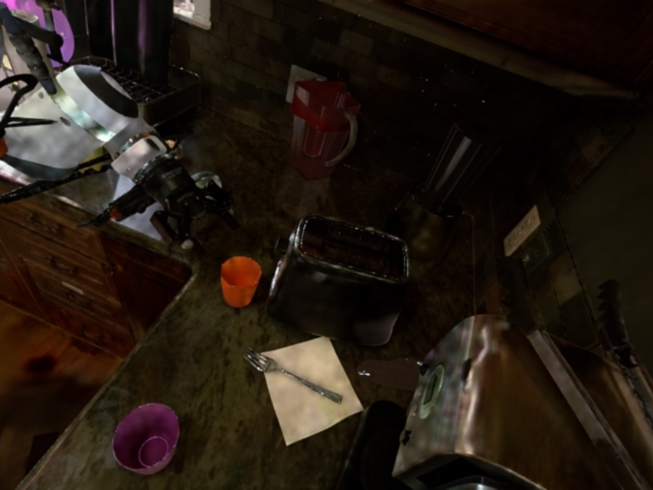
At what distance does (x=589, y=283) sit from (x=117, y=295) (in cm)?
111.5

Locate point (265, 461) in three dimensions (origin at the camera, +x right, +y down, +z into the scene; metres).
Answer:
(-0.094, 0.330, 0.511)

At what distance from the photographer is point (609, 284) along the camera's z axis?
37.0cm

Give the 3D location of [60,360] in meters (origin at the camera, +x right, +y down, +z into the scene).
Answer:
(-1.081, 0.468, 1.348)

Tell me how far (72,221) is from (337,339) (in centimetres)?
69.5

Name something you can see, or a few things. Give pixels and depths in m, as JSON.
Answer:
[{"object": "orange cup", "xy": [235, 276], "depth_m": 0.696}, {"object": "white napkin", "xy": [311, 416], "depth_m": 0.569}, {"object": "red pitcher", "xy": [317, 107], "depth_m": 0.897}, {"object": "silver fork", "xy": [270, 368], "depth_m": 0.604}, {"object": "blender", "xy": [426, 220], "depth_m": 0.860}]

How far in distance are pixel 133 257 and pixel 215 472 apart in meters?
0.512

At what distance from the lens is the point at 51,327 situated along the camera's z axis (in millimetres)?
1425

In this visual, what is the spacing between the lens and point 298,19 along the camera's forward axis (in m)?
0.938

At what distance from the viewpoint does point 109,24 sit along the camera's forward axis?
1060mm

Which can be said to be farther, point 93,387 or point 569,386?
point 93,387

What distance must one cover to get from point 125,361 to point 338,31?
0.940m

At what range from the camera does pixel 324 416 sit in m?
0.576

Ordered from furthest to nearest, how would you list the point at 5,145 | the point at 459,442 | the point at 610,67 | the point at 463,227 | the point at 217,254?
the point at 463,227 > the point at 217,254 > the point at 610,67 > the point at 5,145 > the point at 459,442

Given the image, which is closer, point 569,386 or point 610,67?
point 569,386

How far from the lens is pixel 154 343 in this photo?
23.16 inches

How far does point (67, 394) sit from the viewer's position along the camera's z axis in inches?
50.16

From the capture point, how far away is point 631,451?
0.269 m
